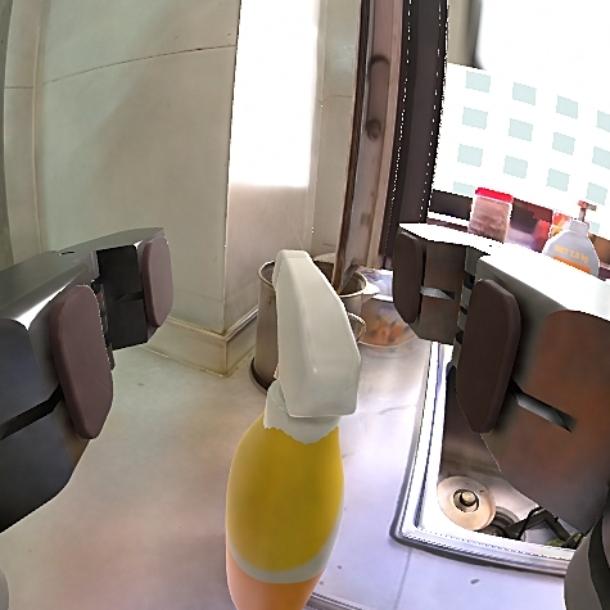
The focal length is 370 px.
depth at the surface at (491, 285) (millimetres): 67
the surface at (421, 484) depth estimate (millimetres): 331
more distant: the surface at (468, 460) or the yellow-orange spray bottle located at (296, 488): surface at (468, 460)
